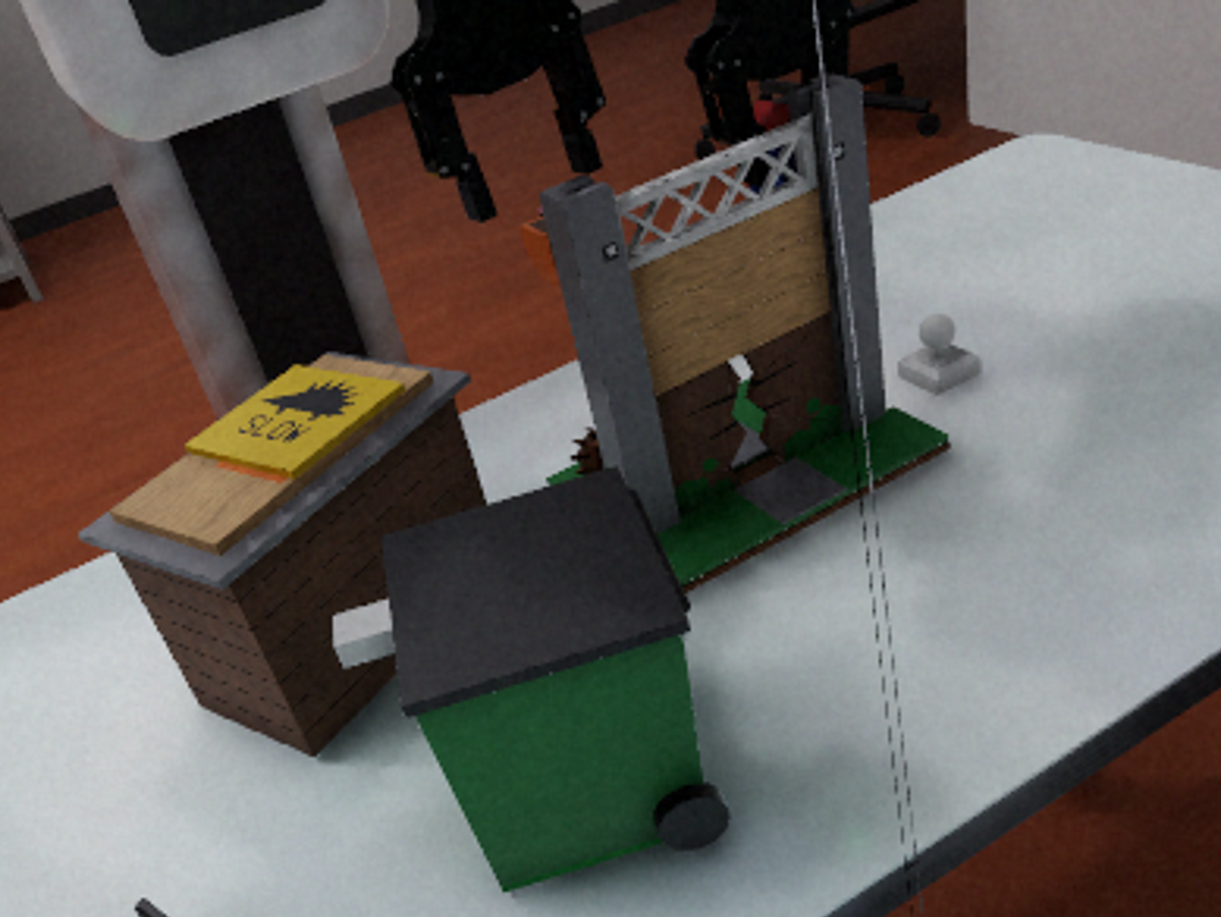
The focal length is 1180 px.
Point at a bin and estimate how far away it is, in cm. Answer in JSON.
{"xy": [547, 620], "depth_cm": 43.5}
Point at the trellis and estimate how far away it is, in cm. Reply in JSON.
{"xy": [654, 193], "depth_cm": 56.5}
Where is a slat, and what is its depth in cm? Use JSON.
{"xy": [773, 268], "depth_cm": 61.8}
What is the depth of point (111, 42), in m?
0.691
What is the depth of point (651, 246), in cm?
57.8
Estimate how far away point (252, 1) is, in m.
0.715
